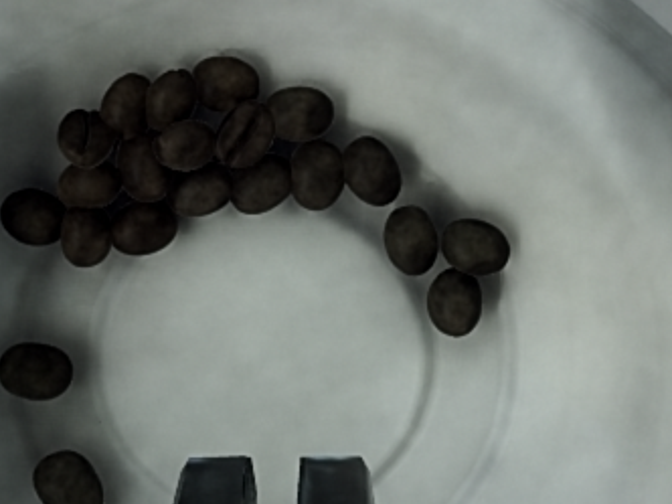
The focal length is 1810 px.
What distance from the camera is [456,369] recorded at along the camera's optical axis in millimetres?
268

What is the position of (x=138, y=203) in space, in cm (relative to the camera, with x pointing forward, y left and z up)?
(25.6, 2.8, 0.7)

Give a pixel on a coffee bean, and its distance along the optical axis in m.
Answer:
(254, 179), 0.254 m

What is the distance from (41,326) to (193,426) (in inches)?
1.04

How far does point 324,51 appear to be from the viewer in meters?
0.25

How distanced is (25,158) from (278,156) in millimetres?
36

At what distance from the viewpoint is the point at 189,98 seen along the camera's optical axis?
250 millimetres

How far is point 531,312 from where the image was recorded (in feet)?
0.86

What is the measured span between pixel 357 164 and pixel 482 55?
2.3 cm

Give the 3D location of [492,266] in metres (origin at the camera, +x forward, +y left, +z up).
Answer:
(0.258, -0.022, -0.002)

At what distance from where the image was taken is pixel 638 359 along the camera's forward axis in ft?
0.85

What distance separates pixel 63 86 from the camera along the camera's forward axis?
0.829 ft

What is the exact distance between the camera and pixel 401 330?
0.27m

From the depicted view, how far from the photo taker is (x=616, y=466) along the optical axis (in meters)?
0.26
